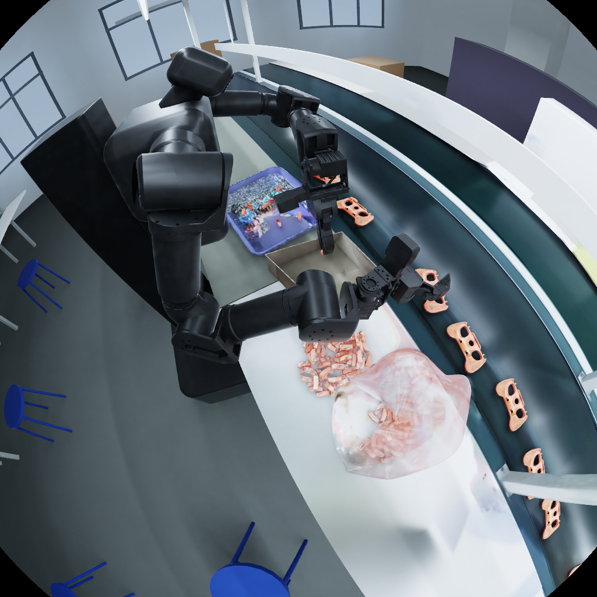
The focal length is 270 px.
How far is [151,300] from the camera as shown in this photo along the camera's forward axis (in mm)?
769

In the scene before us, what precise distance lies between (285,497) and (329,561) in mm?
445

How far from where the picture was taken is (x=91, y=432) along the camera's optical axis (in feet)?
4.12

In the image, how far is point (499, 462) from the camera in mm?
462

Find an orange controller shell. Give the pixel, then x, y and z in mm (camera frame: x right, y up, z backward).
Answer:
[359, 220], at (201, 258, -841)

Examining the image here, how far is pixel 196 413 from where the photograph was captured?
1313 millimetres

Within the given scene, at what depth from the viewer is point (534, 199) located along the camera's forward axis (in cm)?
84.0

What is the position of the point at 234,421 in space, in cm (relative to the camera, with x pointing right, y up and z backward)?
(-33.9, -64.9, -128.0)

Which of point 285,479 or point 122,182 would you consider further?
point 285,479

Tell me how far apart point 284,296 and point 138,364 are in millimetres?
1481

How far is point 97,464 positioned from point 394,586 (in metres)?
1.78

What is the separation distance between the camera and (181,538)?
3.104 feet

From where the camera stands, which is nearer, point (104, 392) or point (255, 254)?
point (255, 254)

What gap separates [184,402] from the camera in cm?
134.6

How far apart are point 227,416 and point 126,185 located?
4.035 feet

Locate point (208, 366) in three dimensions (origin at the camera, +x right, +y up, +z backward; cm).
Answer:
(-39.5, -29.8, -110.3)

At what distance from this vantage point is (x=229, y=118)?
4.779 ft

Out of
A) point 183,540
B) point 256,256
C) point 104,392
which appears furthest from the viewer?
point 104,392
